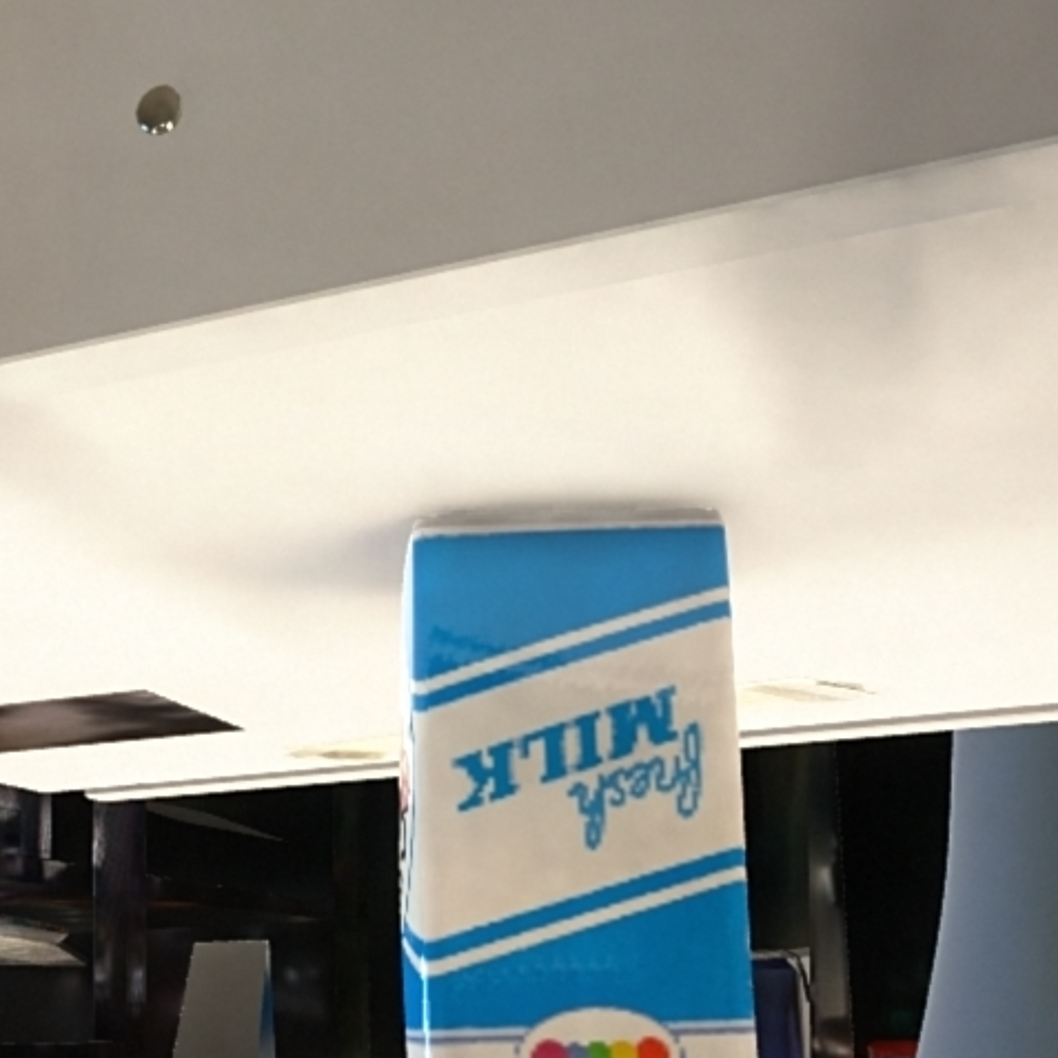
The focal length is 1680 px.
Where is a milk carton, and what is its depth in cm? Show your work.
Pixel: (573, 673)
Endpoints: (401, 956), (749, 936)
Apparent span = sqrt((749 - 401)**2 + (956 - 936)**2) = 349 px
True span ~ 4.1 cm
Depth = focal length * true span / apparent span = 1680 * 4.1 / 349 = 19.7 cm
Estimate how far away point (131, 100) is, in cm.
14.9
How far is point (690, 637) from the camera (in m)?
0.20
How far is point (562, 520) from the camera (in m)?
0.20
